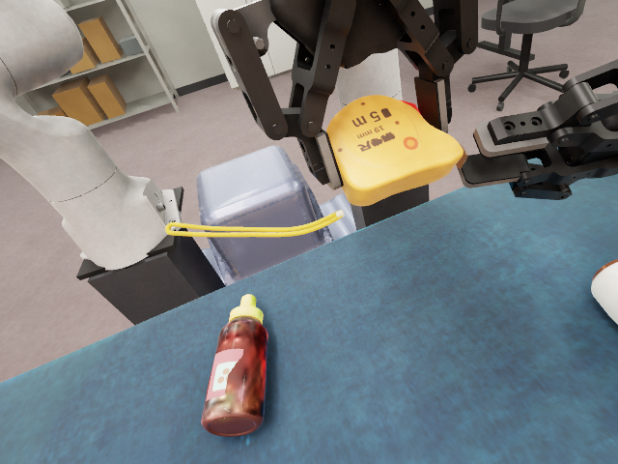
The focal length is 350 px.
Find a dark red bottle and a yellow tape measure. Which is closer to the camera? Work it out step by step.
Dark red bottle: at (241, 391), depth ≈ 34.7 cm
Yellow tape measure: at (396, 155), depth ≈ 20.8 cm
Depths: 20.8 < 34.7
Closer: yellow tape measure
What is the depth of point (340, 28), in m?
0.162
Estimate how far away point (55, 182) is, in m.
0.508
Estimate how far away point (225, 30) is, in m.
0.149
